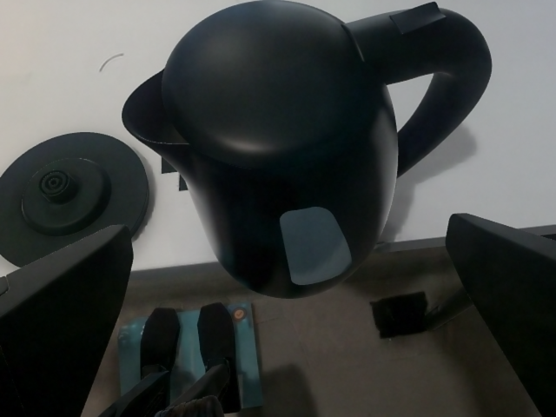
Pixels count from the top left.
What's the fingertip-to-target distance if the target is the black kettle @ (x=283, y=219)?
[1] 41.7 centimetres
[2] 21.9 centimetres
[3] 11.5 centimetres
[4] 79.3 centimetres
3
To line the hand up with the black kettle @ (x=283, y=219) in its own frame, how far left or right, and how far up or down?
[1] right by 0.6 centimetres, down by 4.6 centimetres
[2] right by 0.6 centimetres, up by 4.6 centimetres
1
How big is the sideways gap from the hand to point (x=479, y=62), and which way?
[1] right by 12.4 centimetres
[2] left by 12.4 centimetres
1
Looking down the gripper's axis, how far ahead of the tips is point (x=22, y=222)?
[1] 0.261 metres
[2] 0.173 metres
1
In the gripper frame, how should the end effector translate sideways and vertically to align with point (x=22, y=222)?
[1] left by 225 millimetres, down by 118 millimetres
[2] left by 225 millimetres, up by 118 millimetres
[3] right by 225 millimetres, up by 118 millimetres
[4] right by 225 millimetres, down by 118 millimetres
1
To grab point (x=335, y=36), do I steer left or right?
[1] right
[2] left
1
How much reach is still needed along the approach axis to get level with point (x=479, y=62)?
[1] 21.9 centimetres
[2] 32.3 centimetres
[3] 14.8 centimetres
3
